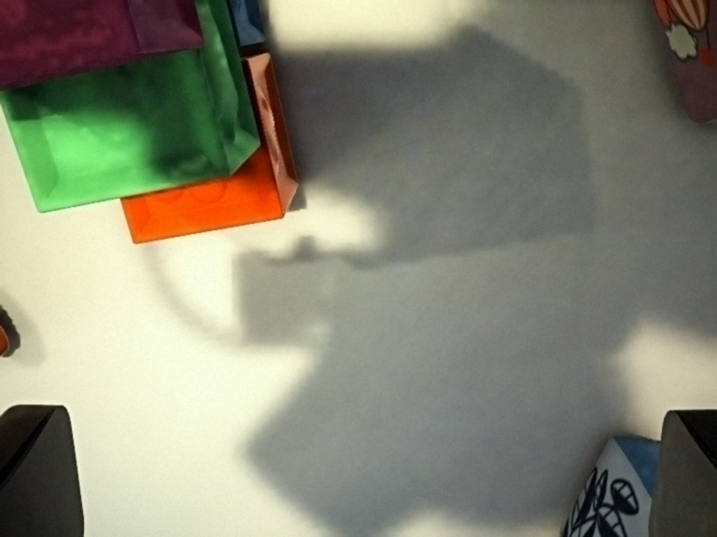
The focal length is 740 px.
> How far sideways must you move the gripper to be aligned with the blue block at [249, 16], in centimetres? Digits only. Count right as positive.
-4.2
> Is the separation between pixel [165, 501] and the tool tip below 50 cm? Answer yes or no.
yes
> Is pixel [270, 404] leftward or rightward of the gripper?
left
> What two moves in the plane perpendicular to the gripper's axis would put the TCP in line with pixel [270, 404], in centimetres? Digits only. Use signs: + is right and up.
-4.1, -11.0
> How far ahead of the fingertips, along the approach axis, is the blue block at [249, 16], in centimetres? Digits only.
20.0
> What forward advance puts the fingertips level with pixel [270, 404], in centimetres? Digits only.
20.8
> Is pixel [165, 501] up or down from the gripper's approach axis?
down
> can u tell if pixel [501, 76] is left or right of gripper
right
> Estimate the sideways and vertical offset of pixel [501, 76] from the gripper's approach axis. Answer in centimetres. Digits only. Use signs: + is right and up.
5.5, 3.5
